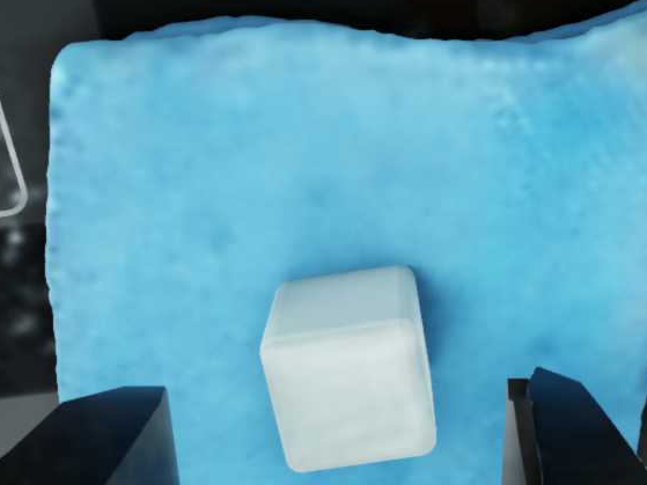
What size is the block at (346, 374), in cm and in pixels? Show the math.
Real size ≈ 3.2 cm
Edge pixels: (331, 274), (360, 463)
Size in pixels = √((360 - 331)² + (463 - 274)²) = 191 px
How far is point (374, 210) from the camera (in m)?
0.140
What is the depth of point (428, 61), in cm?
13.2
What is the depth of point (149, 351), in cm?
14.9
